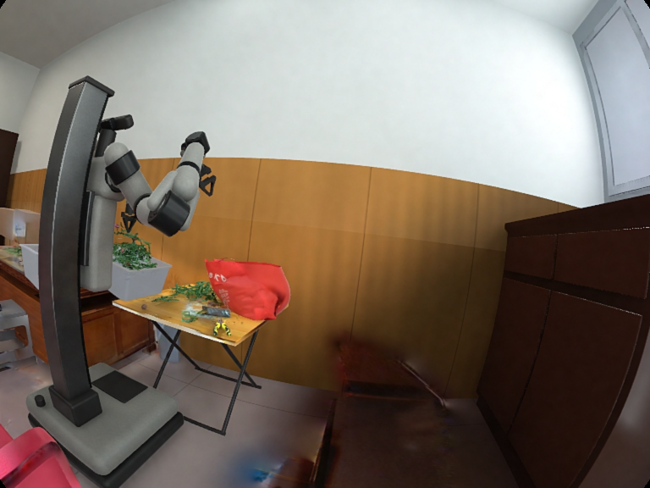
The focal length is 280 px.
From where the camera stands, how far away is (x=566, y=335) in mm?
627

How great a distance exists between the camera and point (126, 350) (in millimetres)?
1173

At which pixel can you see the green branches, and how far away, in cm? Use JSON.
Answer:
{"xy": [127, 257], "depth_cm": 93.5}

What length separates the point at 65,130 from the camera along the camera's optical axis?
0.466m

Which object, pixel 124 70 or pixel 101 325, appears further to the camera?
pixel 124 70

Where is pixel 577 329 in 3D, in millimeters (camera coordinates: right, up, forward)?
(786, -264, 576)

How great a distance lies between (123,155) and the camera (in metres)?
0.580

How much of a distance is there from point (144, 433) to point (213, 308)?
1.805 feet

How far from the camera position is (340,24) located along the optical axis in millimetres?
1399

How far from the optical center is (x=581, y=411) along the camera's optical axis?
438 mm

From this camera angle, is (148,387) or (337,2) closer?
(148,387)

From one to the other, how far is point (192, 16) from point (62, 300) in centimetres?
226.8

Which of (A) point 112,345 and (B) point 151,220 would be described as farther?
(A) point 112,345

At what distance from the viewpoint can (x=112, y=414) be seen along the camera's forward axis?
59.6 centimetres

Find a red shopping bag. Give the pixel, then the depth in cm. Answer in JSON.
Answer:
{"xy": [247, 281], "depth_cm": 110.3}

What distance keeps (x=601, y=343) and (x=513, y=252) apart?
760mm

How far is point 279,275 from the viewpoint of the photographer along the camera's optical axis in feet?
3.877

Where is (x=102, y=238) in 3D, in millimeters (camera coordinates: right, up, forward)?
(-657, 16, 633)

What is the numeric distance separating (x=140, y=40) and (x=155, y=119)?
1.038m
